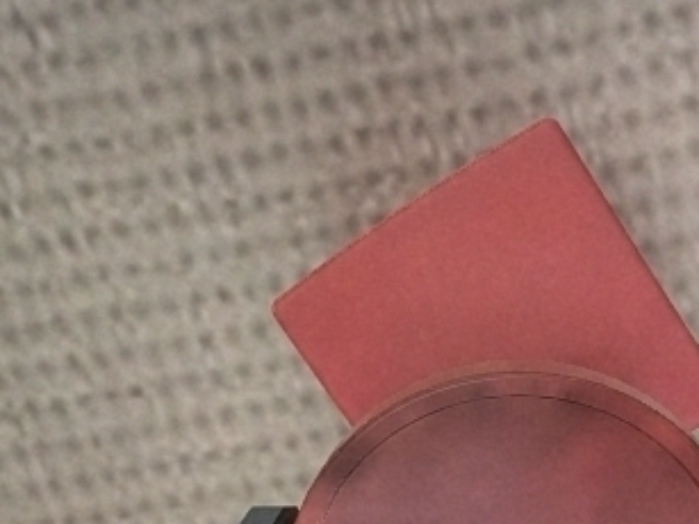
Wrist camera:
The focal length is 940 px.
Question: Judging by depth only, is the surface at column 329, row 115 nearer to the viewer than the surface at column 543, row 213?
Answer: No

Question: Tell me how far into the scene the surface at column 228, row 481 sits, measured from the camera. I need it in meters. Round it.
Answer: 0.28 m

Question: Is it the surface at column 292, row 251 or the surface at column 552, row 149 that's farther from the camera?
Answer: The surface at column 292, row 251

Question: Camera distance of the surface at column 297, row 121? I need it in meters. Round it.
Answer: 0.27 m

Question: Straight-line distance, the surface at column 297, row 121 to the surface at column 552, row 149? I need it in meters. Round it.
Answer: 0.10 m

